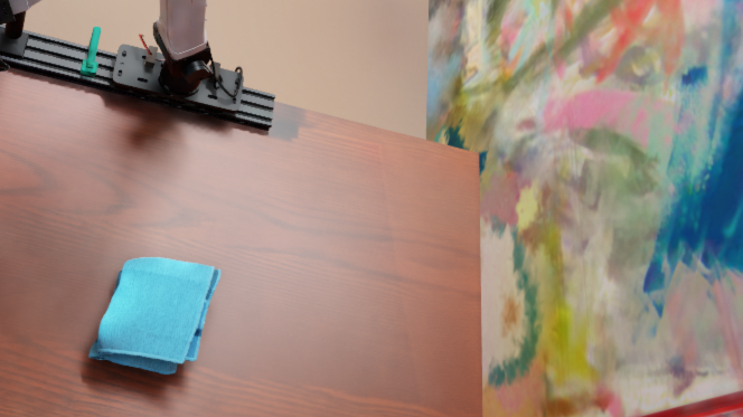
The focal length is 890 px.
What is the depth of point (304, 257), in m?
1.36
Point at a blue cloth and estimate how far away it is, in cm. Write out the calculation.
Pixel: (156, 300)
Edges: (150, 357), (166, 258)
Apparent size = sqrt((166 - 150)^2 + (357 - 258)^2) = 100 px
Actual size ≈ 13.6 cm
Distance = focal length * actual size / apparent size = 890 * 13.6 / 100 = 121.0 cm
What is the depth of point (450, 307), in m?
1.41
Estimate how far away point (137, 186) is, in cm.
132.2
